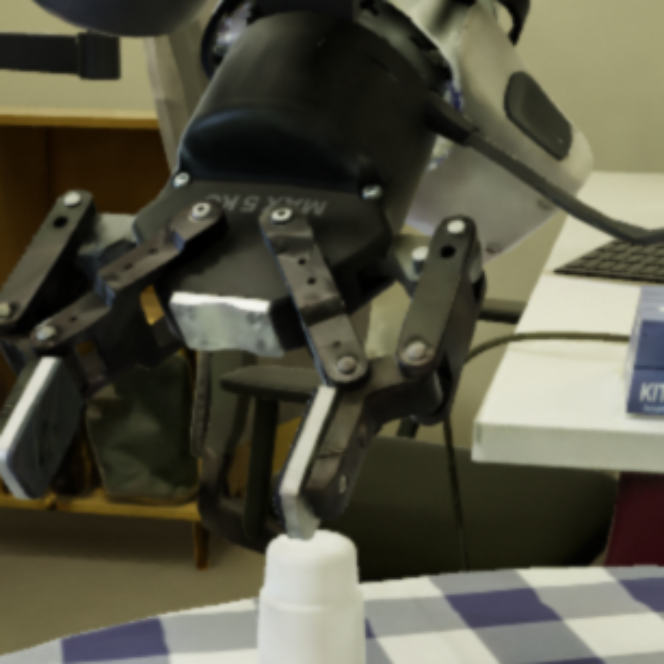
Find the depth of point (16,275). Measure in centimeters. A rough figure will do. Somewhere near 44 centimeters.
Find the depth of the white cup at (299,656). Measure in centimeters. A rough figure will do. The depth is 52 centimeters.
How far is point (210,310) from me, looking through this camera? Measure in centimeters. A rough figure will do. It's roughly 42 centimeters from the lens.
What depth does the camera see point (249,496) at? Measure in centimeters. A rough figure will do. 169 centimeters from the camera.
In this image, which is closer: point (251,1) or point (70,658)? Point (251,1) is the nearer one.
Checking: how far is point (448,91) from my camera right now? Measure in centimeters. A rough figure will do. The depth is 47 centimeters.
